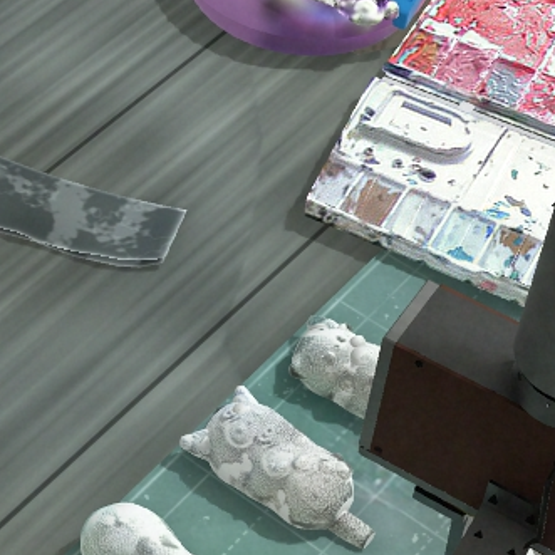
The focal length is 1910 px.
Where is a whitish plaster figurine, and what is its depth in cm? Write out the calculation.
Pixel: (284, 463)
Opposite edges: (211, 417), (375, 534)
Size in the image = sqrt((375 - 211)**2 + (534 - 417)**2) = 201 px
Real size ~ 10.5 cm
Distance = focal length * real size / size in the image = 1910 * 10.5 / 201 = 99.8 cm
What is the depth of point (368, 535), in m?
0.992
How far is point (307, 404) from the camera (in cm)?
106.1
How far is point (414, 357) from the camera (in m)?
0.818
